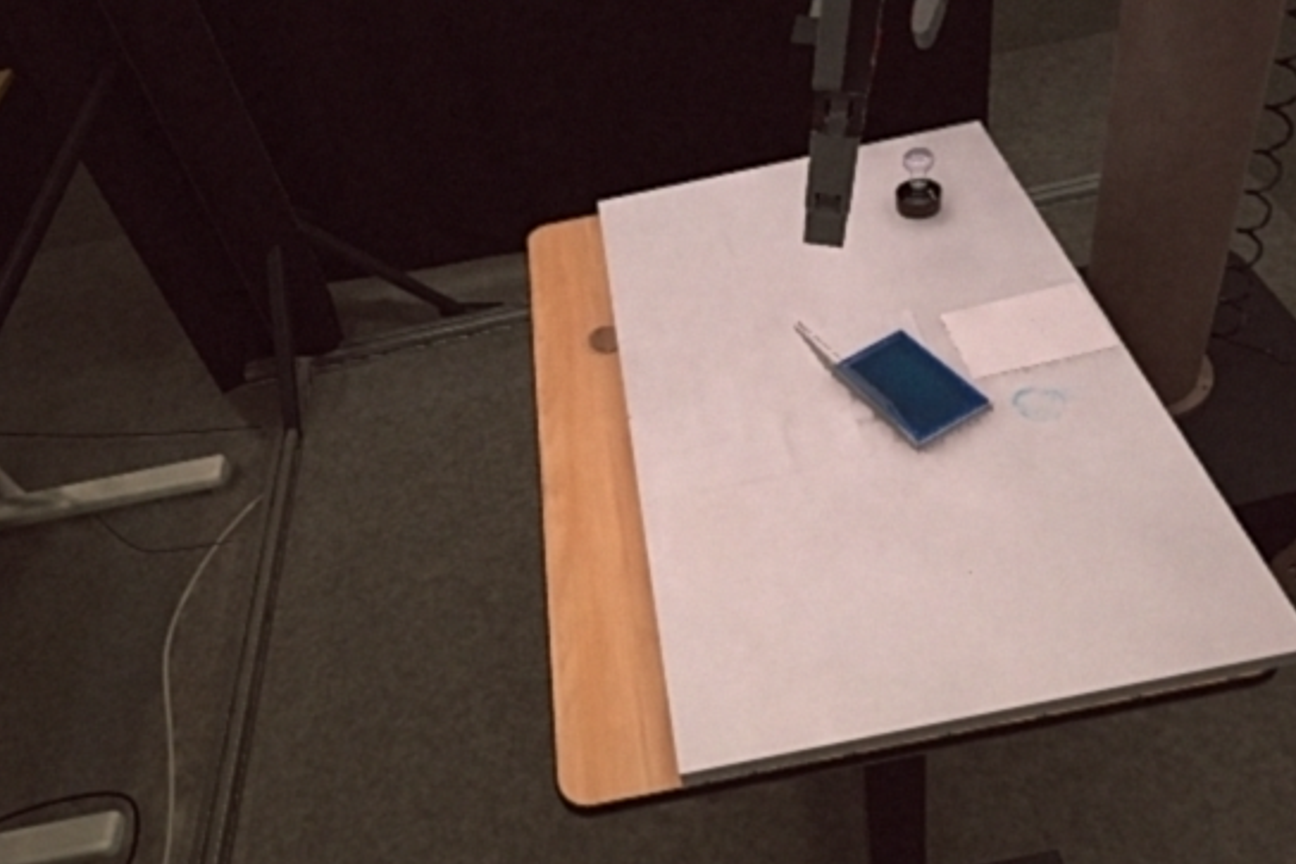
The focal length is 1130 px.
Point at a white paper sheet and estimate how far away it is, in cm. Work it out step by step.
Pixel: (1054, 332)
Endpoints: (955, 346), (1097, 314)
Span in the image = √((1097 − 955)² + (346 − 314)²) = 146 px
Real span ≈ 14.7 cm
Distance = focal length × real span / span in the image = 1130 × 14.7 / 146 = 113.8 cm
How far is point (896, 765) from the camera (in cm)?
106.1
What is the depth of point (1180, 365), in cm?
143.8
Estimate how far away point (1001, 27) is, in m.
2.785
